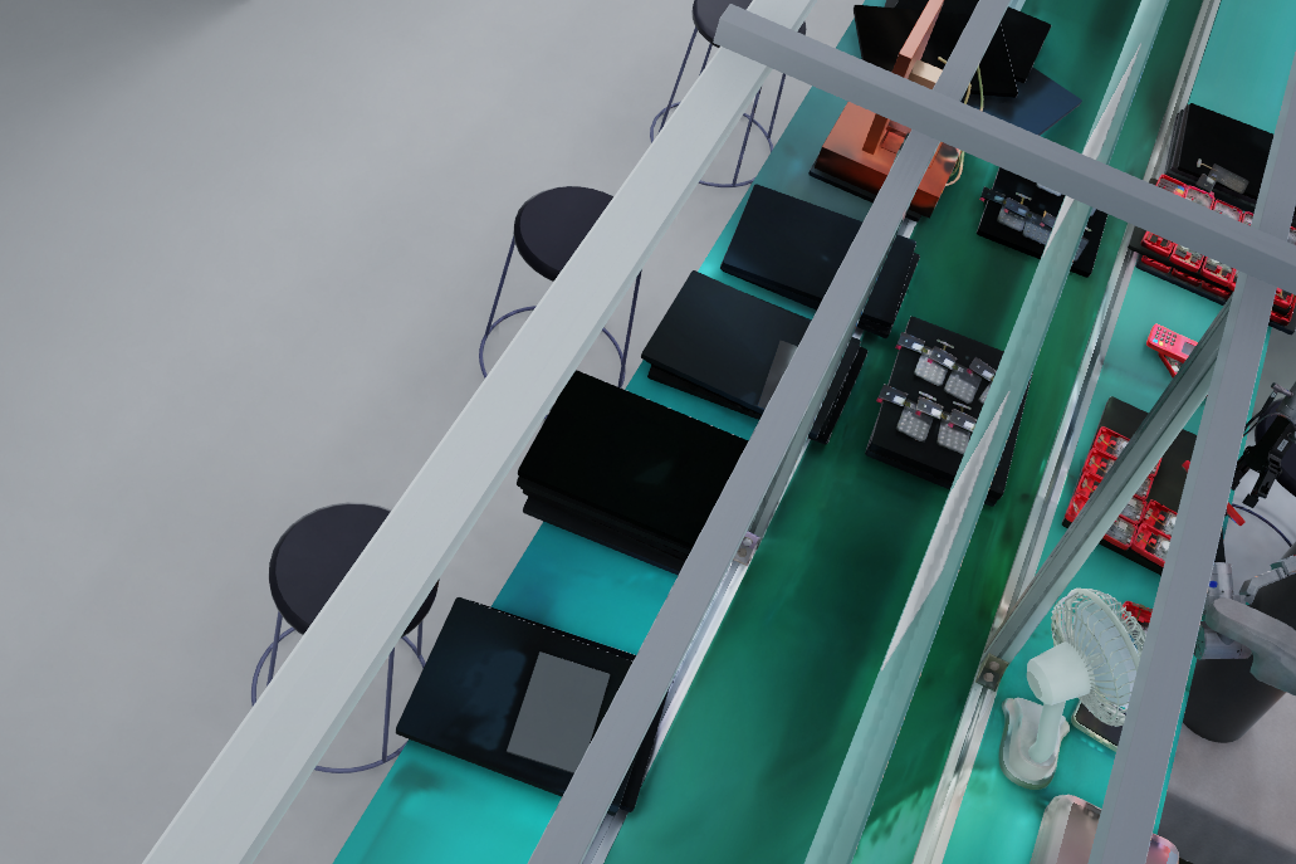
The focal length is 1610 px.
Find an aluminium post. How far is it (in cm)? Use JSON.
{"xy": [1120, 484], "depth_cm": 227.9}
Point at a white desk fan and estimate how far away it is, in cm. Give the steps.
Pixel: (1085, 655)
Edges: (1023, 787), (1121, 605)
Size in the image = sqrt((1121 - 1023)^2 + (787 - 605)^2) = 207 px
Real size: about 33.4 cm
Depth = focal length * real size / size in the image = 1610 * 33.4 / 207 = 259.8 cm
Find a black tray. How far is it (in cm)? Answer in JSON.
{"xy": [482, 674], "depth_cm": 245.1}
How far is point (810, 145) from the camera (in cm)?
344.1
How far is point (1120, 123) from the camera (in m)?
2.116
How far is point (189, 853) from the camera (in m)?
1.269
